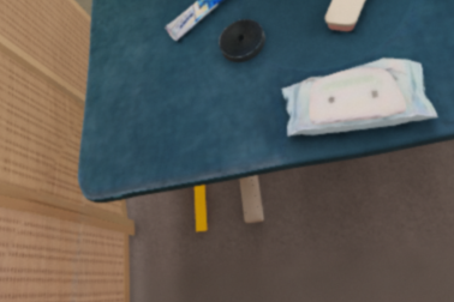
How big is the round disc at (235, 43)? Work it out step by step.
Physical size: about 8.4 cm
Edge pixels: (221, 51), (262, 30)
Apparent size = sqrt((262 - 221)^2 + (51 - 30)^2) = 46 px
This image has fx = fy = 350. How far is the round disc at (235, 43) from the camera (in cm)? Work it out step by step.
Depth = focal length * physical size / apparent size = 350 * 8.4 / 46 = 63.9 cm
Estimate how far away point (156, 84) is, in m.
0.713
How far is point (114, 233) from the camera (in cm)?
133.0
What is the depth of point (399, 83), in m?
0.486
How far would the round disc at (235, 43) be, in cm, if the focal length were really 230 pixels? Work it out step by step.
Depth = focal length * physical size / apparent size = 230 * 8.4 / 46 = 42.0 cm
